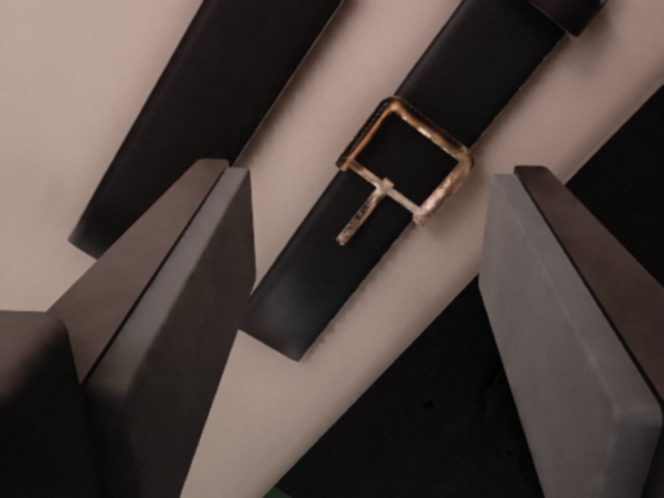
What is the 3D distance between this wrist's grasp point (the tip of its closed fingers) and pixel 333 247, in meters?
0.054

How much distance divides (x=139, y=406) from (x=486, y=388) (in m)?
0.592

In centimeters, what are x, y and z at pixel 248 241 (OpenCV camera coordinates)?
(-1.1, -0.1, 8.5)

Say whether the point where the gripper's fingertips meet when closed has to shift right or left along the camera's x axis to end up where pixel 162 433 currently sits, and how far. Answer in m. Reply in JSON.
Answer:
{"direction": "left", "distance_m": 0.019}

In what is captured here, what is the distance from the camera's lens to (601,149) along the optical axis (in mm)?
499

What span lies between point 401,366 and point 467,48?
50.3cm

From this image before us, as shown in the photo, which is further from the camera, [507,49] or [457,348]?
[457,348]

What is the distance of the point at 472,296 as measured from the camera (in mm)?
562

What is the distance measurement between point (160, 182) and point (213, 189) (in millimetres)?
64

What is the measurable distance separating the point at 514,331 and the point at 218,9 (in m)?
0.087

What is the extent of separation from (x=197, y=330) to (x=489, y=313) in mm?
40

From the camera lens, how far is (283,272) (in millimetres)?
146

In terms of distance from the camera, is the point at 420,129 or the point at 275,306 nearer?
the point at 420,129

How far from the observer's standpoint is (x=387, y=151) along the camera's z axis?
131 millimetres

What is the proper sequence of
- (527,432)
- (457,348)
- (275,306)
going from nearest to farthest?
(527,432)
(275,306)
(457,348)

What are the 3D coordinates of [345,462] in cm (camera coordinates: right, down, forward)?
(1.4, 22.5, 65.4)

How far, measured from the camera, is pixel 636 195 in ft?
1.686

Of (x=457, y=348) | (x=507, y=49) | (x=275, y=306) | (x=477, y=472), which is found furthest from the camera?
(x=477, y=472)

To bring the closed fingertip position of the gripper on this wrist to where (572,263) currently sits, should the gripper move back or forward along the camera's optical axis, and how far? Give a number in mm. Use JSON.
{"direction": "back", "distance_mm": 29}

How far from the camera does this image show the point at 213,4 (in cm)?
12.0

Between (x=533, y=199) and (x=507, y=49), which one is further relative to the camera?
(x=507, y=49)

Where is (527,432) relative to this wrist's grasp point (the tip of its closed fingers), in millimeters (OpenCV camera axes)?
(14, 21, -26)

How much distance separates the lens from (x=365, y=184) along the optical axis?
0.135 meters

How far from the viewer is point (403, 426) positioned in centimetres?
63.0

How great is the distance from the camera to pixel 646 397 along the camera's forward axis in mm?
42

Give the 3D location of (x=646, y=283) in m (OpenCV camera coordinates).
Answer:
(0.028, 0.003, 0.055)

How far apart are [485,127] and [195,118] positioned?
60 mm
